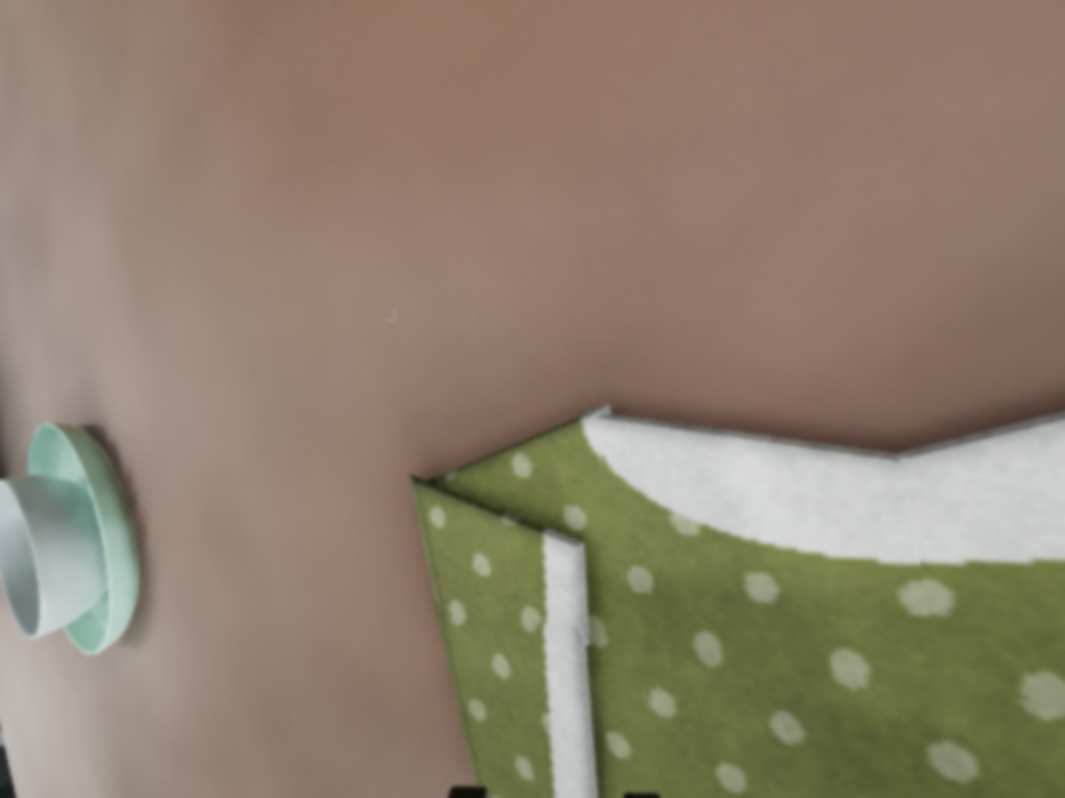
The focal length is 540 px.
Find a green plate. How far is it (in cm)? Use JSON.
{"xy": [49, 450], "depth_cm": 45.7}
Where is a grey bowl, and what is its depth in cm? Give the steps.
Location: (45, 538)
Endpoints: (34, 475), (64, 625)
Size in the image = √((64 - 34)² + (625 - 475)²) = 153 px
Real size ≈ 10.9 cm
Distance = focal length · real size / size in the image = 540 · 10.9 / 153 = 38.5 cm
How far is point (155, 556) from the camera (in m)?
0.38
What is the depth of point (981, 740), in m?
0.12
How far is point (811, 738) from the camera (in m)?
0.14
